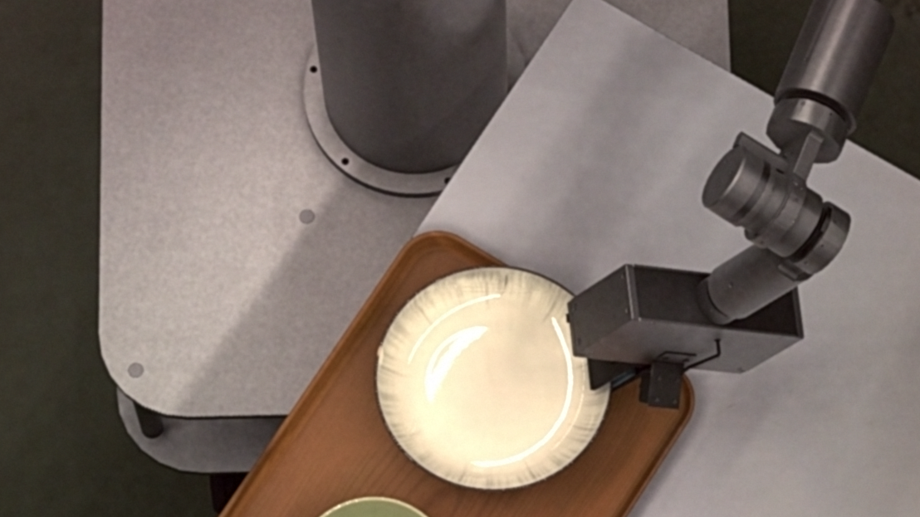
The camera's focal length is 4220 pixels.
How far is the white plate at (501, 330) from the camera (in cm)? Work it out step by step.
Actual span ≈ 17.9 cm
Opposite edges: (442, 275), (534, 485)
Span in pixels = √((534 - 442)² + (485 - 275)²) = 229 px
Distance = focal length × actual span / span in pixels = 4220 × 17.9 / 229 = 329.9 cm
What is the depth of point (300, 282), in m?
3.543
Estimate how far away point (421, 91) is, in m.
3.386
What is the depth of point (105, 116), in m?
3.597
